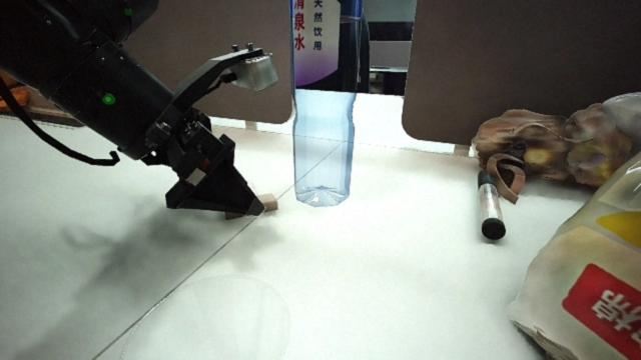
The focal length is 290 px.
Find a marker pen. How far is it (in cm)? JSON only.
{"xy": [484, 179], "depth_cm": 33.2}
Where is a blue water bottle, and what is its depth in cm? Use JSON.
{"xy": [321, 76], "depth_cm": 24.2}
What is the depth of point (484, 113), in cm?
42.7
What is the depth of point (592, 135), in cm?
32.0
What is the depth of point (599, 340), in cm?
13.3
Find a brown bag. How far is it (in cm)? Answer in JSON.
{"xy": [513, 156], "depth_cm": 34.4}
